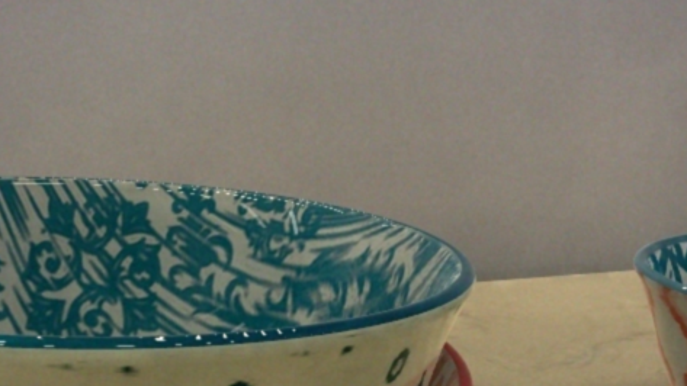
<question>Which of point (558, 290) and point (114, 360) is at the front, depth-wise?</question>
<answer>Checking point (558, 290) against point (114, 360), the one with less depth is point (114, 360).</answer>
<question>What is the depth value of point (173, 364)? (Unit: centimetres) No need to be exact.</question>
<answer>From where the picture was taken, point (173, 364) is about 9 cm away.</answer>
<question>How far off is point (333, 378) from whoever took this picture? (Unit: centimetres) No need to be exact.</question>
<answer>Point (333, 378) is at a depth of 11 cm.</answer>
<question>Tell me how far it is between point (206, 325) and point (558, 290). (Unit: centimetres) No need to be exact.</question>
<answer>The distance separating point (206, 325) and point (558, 290) is roughly 28 cm.</answer>
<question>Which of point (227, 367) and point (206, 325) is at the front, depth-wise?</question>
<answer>Between point (227, 367) and point (206, 325), the lens is nearest to point (227, 367).</answer>
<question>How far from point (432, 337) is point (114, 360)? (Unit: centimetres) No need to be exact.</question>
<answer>Straight-line distance, point (114, 360) to point (432, 337): 5 cm.</answer>
